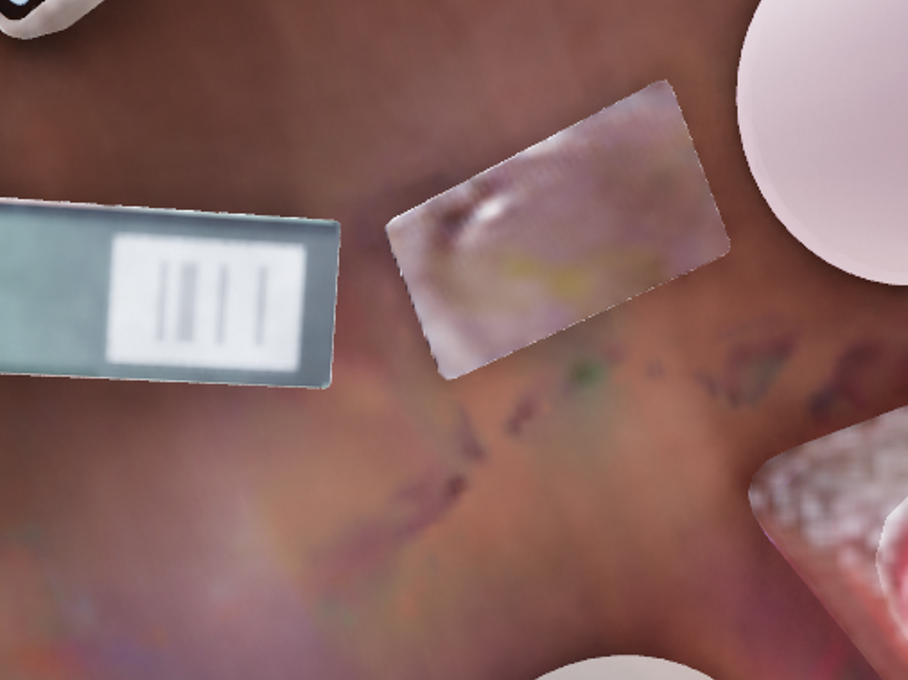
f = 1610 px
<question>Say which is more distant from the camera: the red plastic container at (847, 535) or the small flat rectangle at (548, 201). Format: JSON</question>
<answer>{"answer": "small flat rectangle"}</answer>
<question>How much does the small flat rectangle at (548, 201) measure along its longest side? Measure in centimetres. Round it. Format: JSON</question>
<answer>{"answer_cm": 5}</answer>
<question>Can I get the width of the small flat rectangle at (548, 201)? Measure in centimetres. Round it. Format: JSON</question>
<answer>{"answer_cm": 3}</answer>
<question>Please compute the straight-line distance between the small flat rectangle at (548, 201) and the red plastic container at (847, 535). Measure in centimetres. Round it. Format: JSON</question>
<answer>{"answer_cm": 9}</answer>
